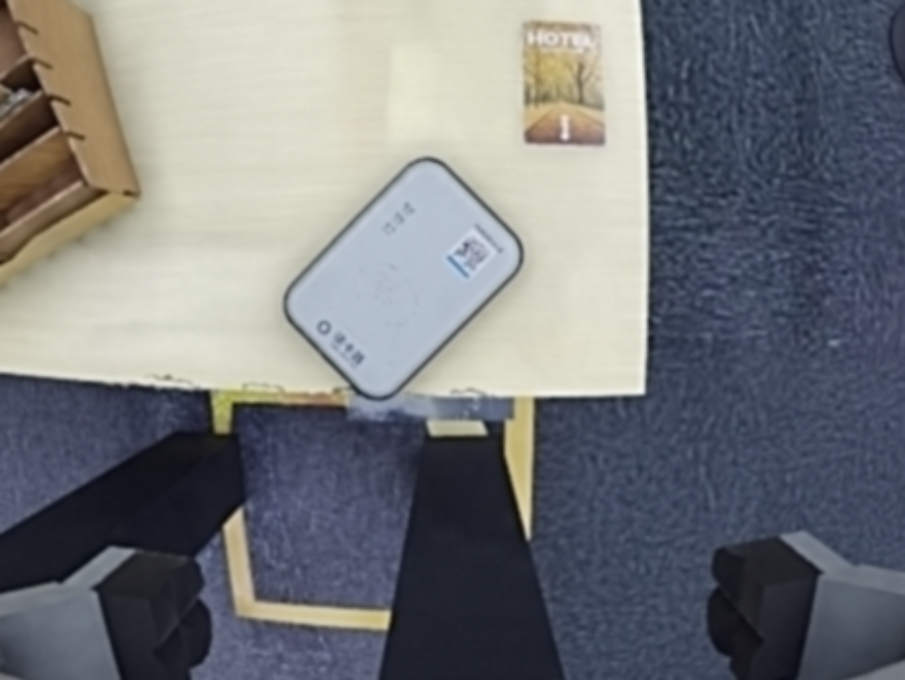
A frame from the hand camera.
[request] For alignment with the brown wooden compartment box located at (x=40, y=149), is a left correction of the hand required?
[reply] Yes
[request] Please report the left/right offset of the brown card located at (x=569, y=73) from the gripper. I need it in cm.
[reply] Right 7 cm
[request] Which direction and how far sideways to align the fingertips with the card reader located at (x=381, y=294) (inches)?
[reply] Left 2 in
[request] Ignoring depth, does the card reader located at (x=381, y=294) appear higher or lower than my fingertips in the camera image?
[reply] Higher
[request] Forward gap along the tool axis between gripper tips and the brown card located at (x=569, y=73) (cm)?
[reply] 29 cm
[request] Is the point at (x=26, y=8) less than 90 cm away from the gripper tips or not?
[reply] Yes
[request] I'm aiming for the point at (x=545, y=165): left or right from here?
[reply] Right
